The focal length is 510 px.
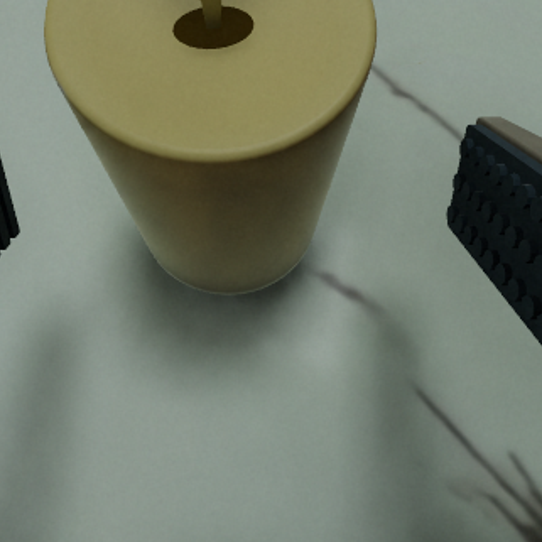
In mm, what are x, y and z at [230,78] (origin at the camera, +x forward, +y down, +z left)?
(73, -29, 6)

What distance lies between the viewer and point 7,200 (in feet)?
0.28

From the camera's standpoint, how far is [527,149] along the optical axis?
0.07 meters

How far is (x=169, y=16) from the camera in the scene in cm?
7.6

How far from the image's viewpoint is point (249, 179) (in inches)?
2.87

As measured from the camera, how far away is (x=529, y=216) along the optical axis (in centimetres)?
6.7

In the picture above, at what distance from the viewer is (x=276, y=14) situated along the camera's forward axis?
3.03 inches

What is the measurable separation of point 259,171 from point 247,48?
0.02 metres

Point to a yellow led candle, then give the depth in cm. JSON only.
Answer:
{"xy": [245, 83], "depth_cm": 7.3}

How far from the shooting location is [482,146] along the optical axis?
0.08 metres

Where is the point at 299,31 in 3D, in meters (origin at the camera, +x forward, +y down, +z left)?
(0.075, -0.037, -0.004)

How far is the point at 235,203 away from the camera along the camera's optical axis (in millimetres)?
80
